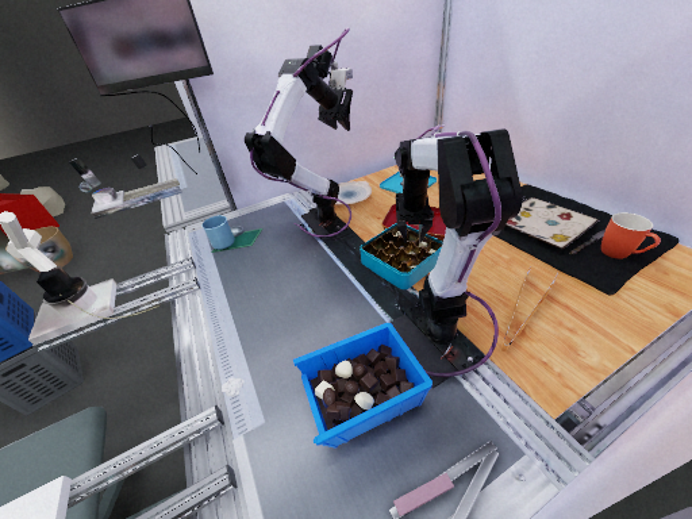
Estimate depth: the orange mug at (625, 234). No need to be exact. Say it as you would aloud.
thirty inches
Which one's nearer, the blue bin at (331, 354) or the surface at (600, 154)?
the blue bin at (331, 354)
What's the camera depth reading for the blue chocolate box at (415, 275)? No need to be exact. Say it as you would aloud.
thirty-two inches
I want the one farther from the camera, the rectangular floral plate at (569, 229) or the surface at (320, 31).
the surface at (320, 31)
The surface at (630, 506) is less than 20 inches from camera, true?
no
